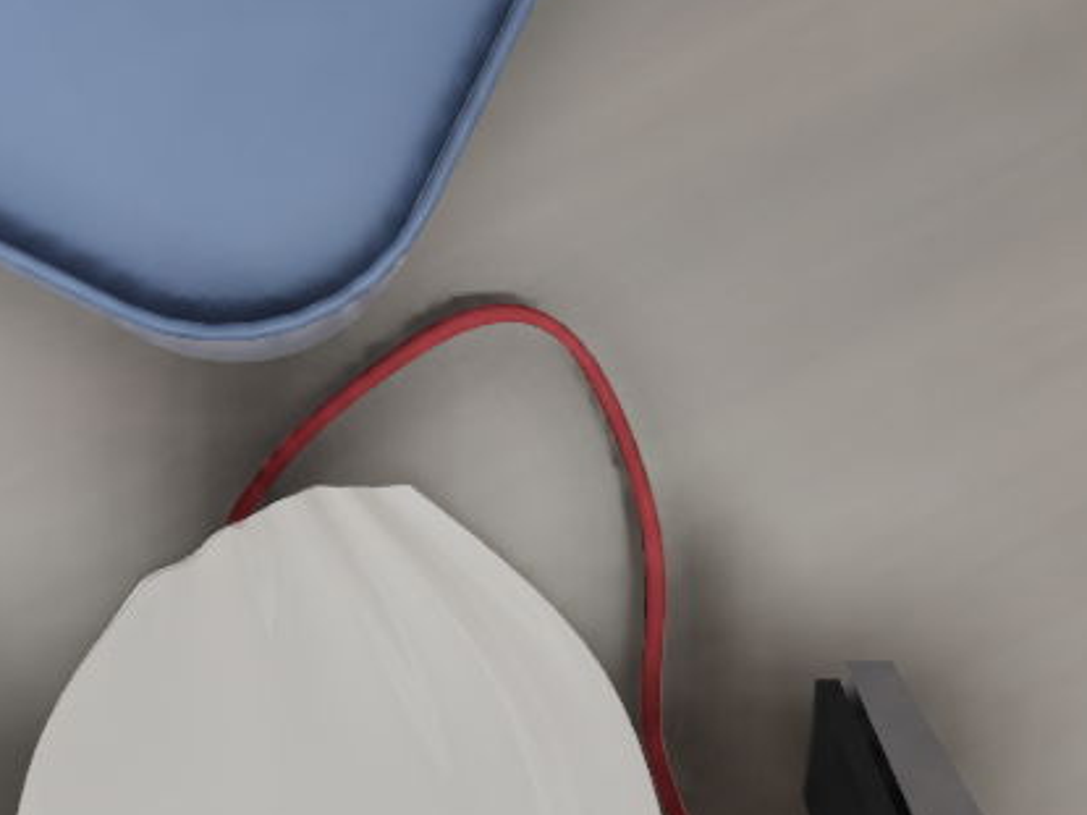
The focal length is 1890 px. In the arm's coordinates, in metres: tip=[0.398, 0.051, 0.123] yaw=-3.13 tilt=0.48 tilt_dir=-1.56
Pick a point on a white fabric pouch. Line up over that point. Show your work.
White fabric pouch: at (386, 719)
Going straight down, the gripper lands at: (330, 667)
Error right in the picture ~ 0.006 m
Error up in the picture ~ -0.005 m
Picture right, in the arm's axes = (cos(yaw), sin(yaw)) = (cos(-3.13), sin(-3.13)) = (-1.000, -0.012)
Picture up, in the arm's axes = (-sin(yaw), cos(yaw)) = (0.012, -1.000)
Move = error right * picture right + error up * picture up = 0.006 * (-1.000, -0.012) + (-0.005) * (0.012, -1.000) = (-0.006, 0.005) m
New position = tip + move = (0.398, 0.051) + (-0.006, 0.005) = (0.392, 0.056) m
Distance to move = sqrt((-0.006)**2 + 0.005**2) = 0.008 m
Lined up before moving (within 0.02 m)? 0.008 < 0.02, so yes
